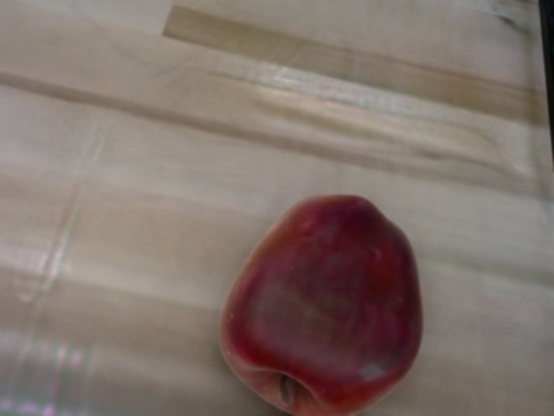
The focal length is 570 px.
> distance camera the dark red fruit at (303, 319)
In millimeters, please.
It's about 162 mm away.
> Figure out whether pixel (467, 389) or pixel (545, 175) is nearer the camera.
pixel (467, 389)
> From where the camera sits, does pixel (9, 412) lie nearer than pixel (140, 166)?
Yep
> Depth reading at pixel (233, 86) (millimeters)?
It's about 272 mm away.
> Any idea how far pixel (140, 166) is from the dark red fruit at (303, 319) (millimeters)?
~116 mm
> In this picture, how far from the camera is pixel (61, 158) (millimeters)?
Looks like 240 mm.
